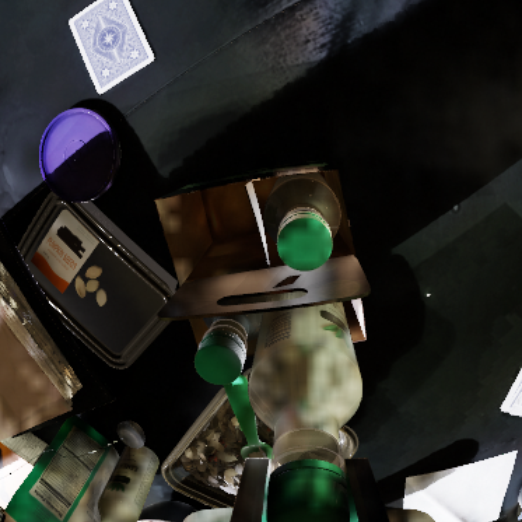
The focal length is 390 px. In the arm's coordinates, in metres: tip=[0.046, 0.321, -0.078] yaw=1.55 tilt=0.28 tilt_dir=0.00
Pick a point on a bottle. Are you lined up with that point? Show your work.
Bottle: at (126, 493)
Spot straight below the gripper: (306, 454)
Error right in the image: about -0.186 m
Error up in the image: about -0.246 m
Image right, in the arm's axes = (cos(yaw), sin(yaw)) = (cos(1.55), sin(1.55)) = (0.021, 1.000)
Image up, in the arm's axes = (-sin(yaw), cos(yaw)) = (-1.000, 0.021)
Move = error right * image right + error up * image up = -0.186 * (0.021, 1.000) + (-0.246) * (-1.000, 0.021) = (0.242, -0.191) m
Target = tip + move = (0.046, 0.321) + (0.242, -0.191) = (0.288, 0.130) m
Distance to move = sqrt(0.242^2 + (-0.191)^2) = 0.308 m
Lined up (within 0.02 m)? 0.308 >= 0.02, so no
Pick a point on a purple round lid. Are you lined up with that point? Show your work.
Purple round lid: at (84, 168)
Spot straight below the gripper: (306, 454)
Error right in the image: about -0.198 m
Error up in the image: about 0.084 m
Image right, in the arm's axes = (cos(yaw), sin(yaw)) = (cos(1.55), sin(1.55)) = (0.021, 1.000)
Image up, in the arm's axes = (-sin(yaw), cos(yaw)) = (-1.000, 0.021)
Move = error right * image right + error up * image up = -0.198 * (0.021, 1.000) + 0.084 * (-1.000, 0.021) = (-0.088, -0.196) m
Target = tip + move = (0.046, 0.321) + (-0.088, -0.196) = (-0.042, 0.125) m
Distance to move = sqrt((-0.088)^2 + (-0.196)^2) = 0.215 m
Lined up (within 0.02 m)? 0.215 >= 0.02, so no
